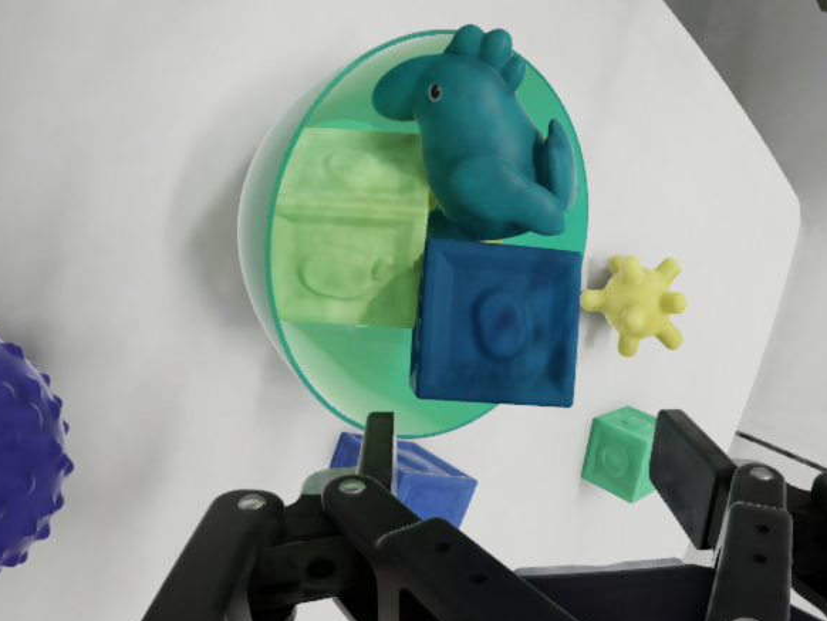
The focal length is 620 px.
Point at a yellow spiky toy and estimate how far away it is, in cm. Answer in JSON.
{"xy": [642, 297], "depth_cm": 38.0}
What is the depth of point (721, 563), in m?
0.08
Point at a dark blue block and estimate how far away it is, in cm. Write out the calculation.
Location: (463, 337)
Opposite edges: (490, 403), (501, 244)
Apparent size = sqrt((501 - 490)^2 + (403 - 244)^2) = 159 px
Physical size ≈ 5.3 cm
Distance from the camera = focal length * physical size / apparent size = 620 * 5.3 / 159 = 20.7 cm
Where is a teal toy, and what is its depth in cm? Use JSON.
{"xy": [475, 108], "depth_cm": 18.2}
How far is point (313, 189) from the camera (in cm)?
19.6
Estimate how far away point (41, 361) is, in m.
0.21
